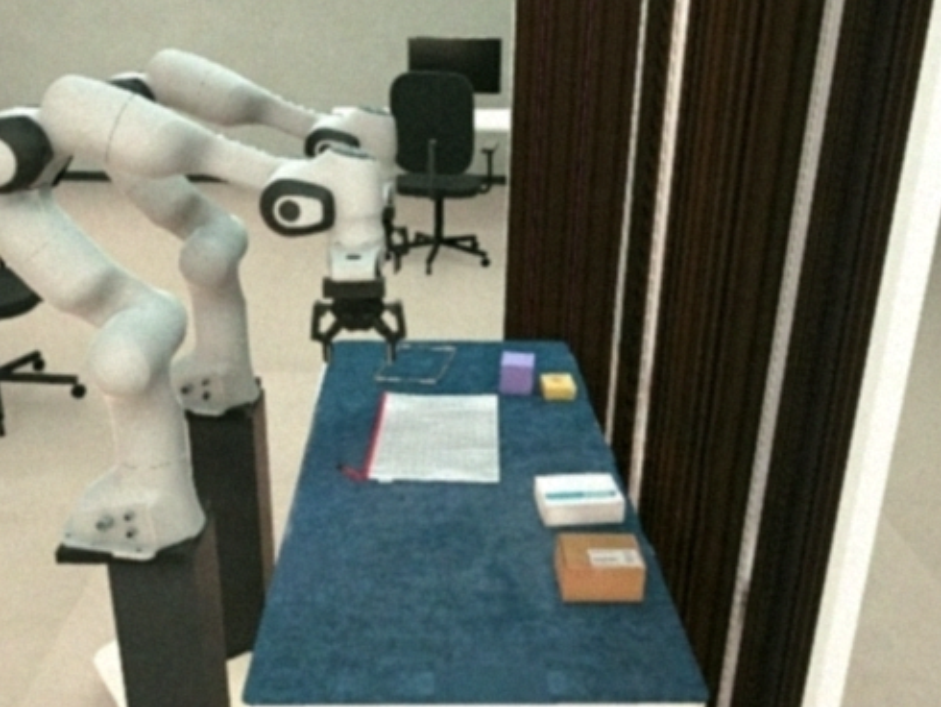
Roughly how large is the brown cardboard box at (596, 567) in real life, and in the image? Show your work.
Real size ≈ 13.7 cm
Edges: (555, 567), (644, 567)
Size in pixels = 644 - 555 = 89 px
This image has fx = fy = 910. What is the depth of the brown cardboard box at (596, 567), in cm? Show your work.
Distance from the camera = focal length * real size / size in pixels = 910 * 13.7 / 89 = 140.1 cm
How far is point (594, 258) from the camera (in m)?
2.359
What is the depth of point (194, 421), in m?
1.942
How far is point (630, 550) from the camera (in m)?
1.403
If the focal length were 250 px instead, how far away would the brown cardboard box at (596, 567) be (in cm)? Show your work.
Distance from the camera = focal length * real size / size in pixels = 250 * 13.7 / 89 = 38.5 cm
